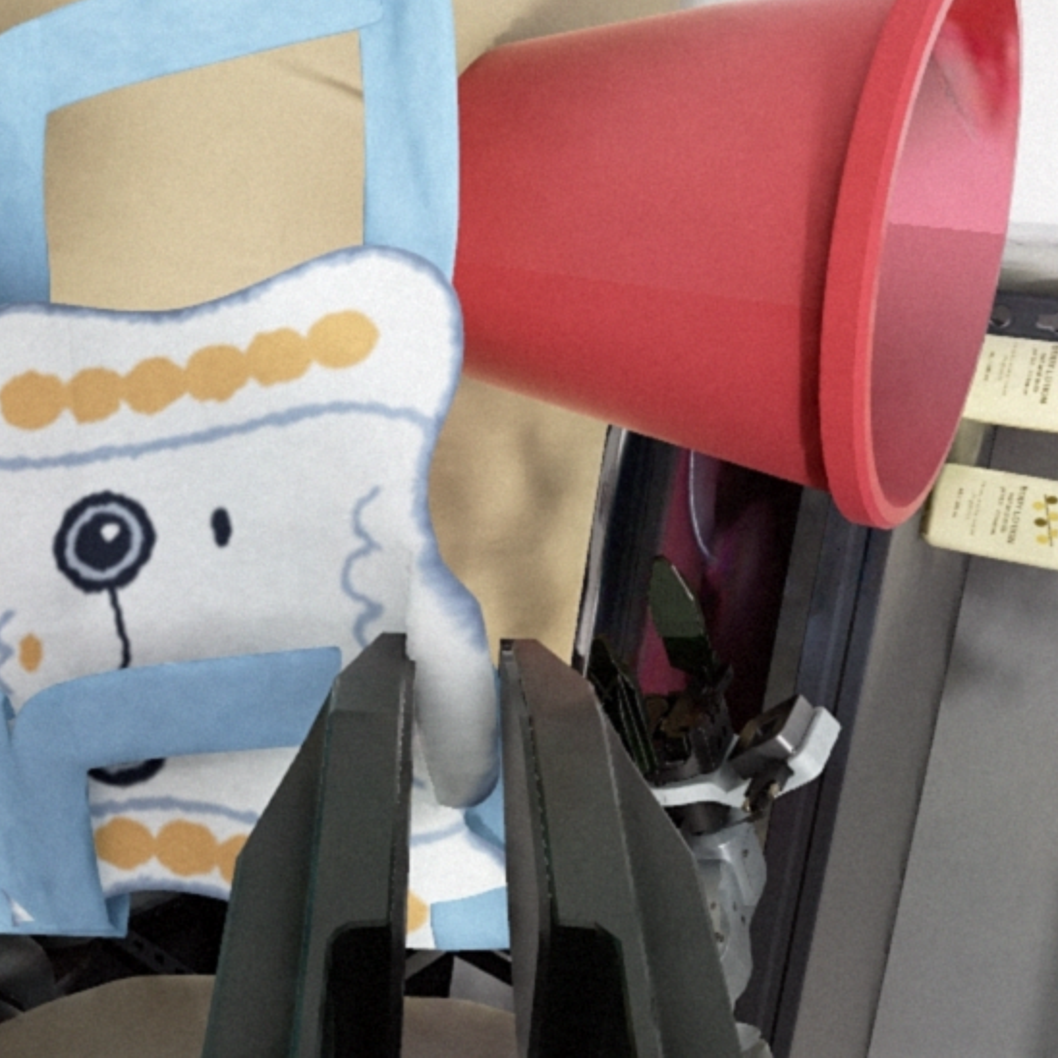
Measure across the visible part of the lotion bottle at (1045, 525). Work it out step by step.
Real span ≈ 6.8 cm
Endpoints: (1038, 567), (1054, 481)
Apparent span = √((1054 - 1038)² + (567 - 481)²) = 87 px
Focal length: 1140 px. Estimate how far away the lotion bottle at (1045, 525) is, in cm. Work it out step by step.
Depth = focal length · real span / apparent span = 1140 · 6.8 / 87 = 89.1 cm
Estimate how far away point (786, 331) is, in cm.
56.1
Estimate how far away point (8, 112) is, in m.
0.19
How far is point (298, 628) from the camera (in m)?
0.17
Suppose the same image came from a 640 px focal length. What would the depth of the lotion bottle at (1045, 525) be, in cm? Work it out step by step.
Depth = focal length · real span / apparent span = 640 · 6.8 / 87 = 50.0 cm
